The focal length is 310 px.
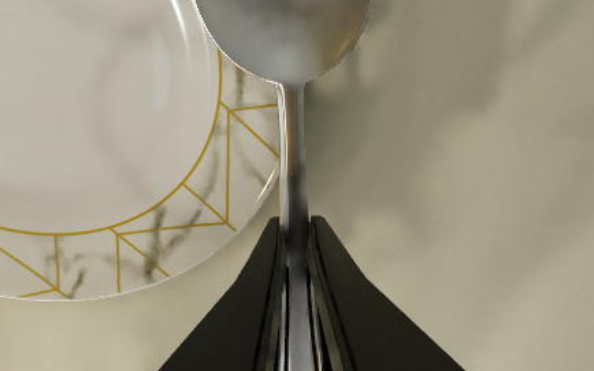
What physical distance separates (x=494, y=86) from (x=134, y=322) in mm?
260

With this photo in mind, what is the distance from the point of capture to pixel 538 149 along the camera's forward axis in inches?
6.69

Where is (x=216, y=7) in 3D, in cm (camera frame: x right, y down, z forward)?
(-1.7, -3.8, 5.9)

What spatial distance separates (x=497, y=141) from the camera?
167 millimetres

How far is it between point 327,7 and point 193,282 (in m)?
0.188

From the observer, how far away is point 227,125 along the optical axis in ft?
0.470

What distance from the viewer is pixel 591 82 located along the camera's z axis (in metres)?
0.152

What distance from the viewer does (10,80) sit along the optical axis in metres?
0.142

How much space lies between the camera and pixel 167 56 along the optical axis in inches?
5.41

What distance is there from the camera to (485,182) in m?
0.179

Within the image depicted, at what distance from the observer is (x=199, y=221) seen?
0.541 ft

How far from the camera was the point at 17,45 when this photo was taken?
13.5cm

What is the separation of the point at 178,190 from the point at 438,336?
20.4 cm

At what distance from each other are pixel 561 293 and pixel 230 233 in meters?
0.228

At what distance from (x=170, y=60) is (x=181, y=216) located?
78mm

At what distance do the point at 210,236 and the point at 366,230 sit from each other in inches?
3.57

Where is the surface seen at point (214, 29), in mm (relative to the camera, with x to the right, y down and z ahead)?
(-17, -33, 60)

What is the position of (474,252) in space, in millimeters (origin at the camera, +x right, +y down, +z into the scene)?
(113, 39, 202)
